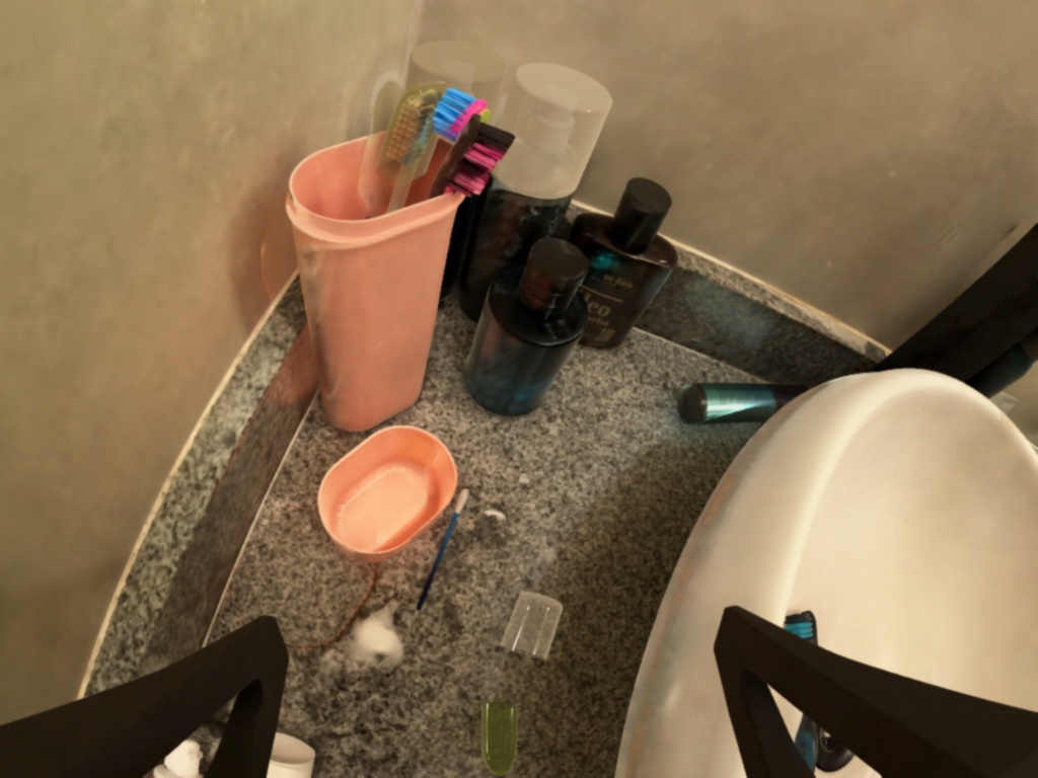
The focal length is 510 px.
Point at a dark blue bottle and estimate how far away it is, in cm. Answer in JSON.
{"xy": [524, 367], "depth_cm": 25.3}
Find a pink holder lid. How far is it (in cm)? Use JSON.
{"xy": [399, 495], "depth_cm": 25.9}
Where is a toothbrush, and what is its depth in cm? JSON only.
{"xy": [483, 154], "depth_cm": 14.9}
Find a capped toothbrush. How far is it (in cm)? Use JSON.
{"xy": [402, 155], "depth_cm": 16.1}
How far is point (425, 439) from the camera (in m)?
0.242
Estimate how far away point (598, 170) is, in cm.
28.2
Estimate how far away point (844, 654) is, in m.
0.234
